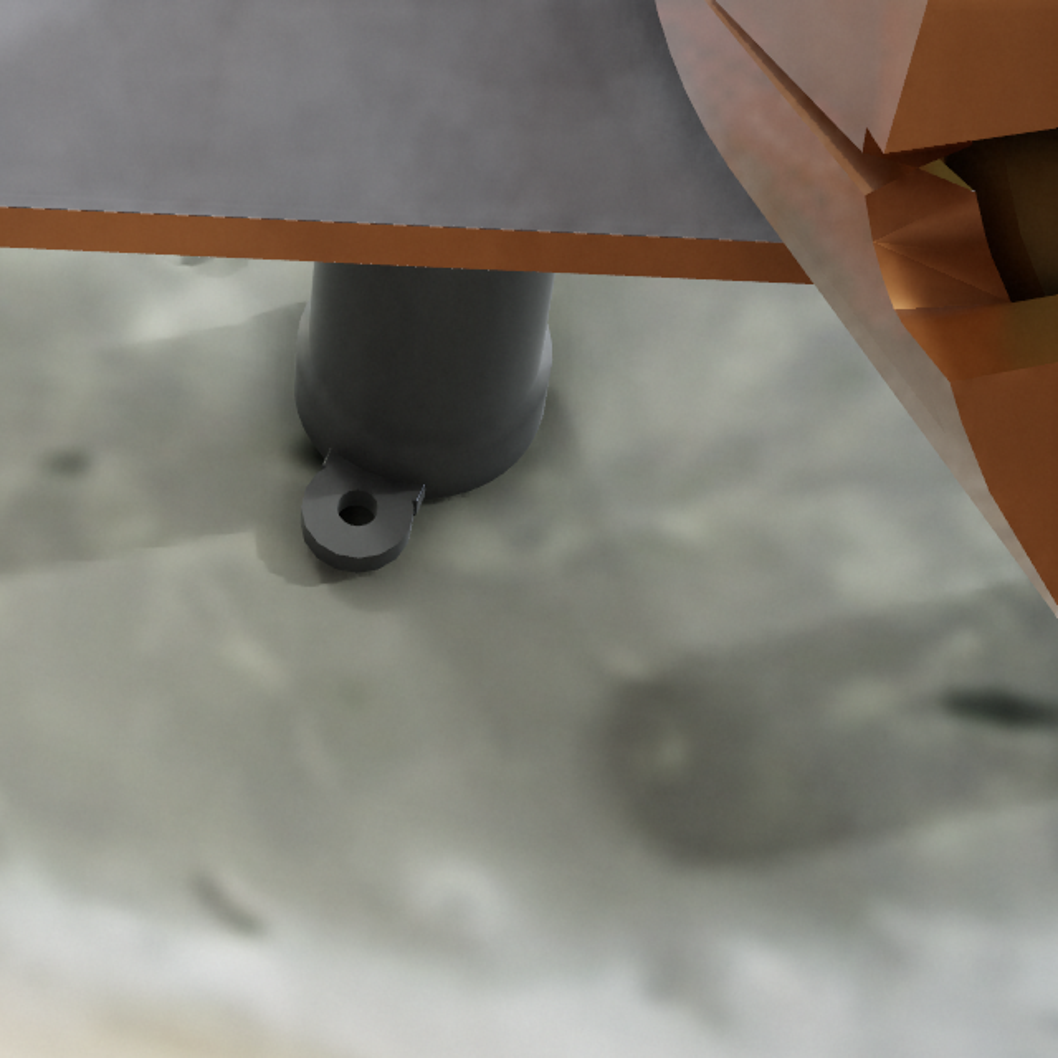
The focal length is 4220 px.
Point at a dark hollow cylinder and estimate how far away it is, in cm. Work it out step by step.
Position in the image: (428, 390)
Edges: (299, 415), (538, 426)
Apparent size = √((538 − 299)² + (426 − 415)²) = 239 px
True size ≈ 2.2 cm
Distance from the camera = focal length × true size ÷ apparent size = 4220 × 2.2 ÷ 239 = 38.8 cm
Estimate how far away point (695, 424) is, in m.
0.397
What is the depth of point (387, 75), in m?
0.204
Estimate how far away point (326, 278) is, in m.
0.372
